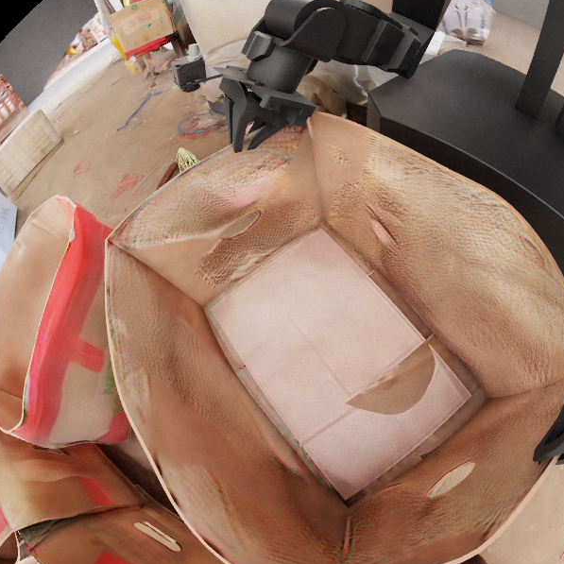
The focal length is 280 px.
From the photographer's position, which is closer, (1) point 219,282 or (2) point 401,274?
(2) point 401,274

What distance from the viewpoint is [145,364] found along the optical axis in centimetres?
26.4

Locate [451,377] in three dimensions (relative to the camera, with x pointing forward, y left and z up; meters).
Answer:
(0.349, -0.248, -0.137)

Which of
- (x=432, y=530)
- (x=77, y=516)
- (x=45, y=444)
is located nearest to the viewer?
(x=432, y=530)

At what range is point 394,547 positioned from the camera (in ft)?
0.522

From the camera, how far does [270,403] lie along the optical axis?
41.3 centimetres

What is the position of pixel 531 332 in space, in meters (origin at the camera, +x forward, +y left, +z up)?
(0.214, -0.261, -0.046)

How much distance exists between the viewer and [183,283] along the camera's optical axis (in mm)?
440

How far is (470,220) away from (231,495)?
365 mm

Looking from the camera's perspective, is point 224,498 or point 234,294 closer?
point 224,498

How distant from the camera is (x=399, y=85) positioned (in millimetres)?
415

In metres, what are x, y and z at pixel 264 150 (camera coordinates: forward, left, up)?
(0.323, 0.024, 0.160)

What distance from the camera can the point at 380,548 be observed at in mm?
167

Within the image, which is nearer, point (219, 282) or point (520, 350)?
point (520, 350)

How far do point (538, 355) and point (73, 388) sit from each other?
0.595 metres

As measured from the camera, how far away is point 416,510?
20.5 cm

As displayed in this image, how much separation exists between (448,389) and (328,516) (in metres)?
0.246

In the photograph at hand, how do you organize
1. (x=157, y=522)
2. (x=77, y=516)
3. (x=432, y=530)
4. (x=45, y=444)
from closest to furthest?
(x=432, y=530) → (x=77, y=516) → (x=45, y=444) → (x=157, y=522)

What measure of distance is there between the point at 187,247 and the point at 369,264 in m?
0.297

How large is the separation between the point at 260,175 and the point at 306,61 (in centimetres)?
15.5

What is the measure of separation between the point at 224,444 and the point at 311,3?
1.476ft

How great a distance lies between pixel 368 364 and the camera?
38.9cm

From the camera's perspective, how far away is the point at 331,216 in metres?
0.495
